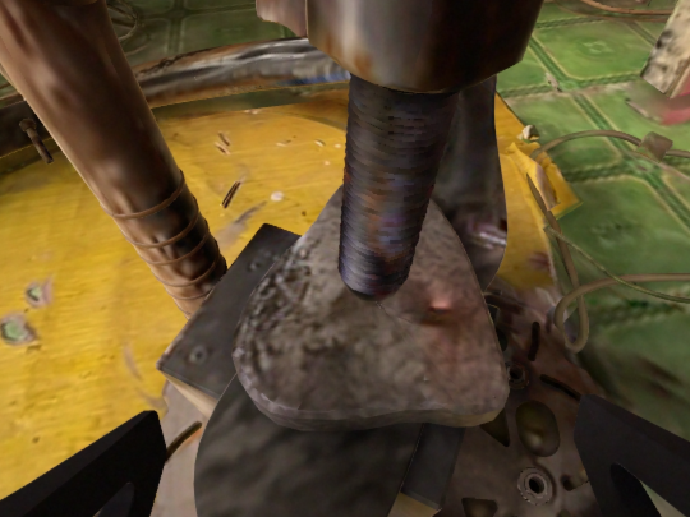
- pixel (331, 234) range from camera (meters): 0.176
- the brown power cord at (651, 148) depth estimate (meters): 0.402
- deeper object, pixel (136, 86) vs pixel (344, 442): pixel (344, 442)
- lens-to-pixel (68, 497) distance (meters): 0.074
- greater camera distance (pixel (385, 483), pixel (428, 261)): pixel (428, 261)
- pixel (346, 350) range from camera (meters): 0.148
